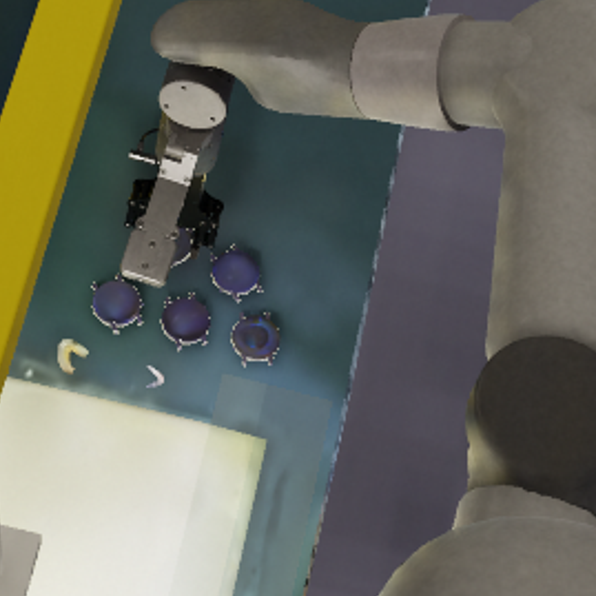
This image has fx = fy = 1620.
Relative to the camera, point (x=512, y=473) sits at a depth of 1.0 meters.
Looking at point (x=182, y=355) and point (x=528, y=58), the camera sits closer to point (x=528, y=58).
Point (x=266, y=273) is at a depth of 1.7 meters.
